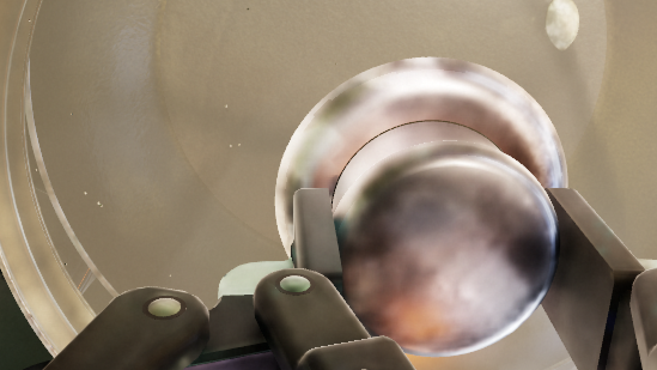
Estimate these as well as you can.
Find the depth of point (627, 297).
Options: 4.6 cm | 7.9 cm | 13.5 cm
13.5 cm
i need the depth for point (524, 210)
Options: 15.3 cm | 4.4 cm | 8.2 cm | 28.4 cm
15.3 cm
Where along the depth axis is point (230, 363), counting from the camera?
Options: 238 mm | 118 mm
118 mm
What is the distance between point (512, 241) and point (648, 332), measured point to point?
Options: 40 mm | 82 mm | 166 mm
40 mm
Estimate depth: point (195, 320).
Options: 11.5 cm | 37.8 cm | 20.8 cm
11.5 cm
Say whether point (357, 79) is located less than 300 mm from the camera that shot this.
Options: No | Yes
Yes
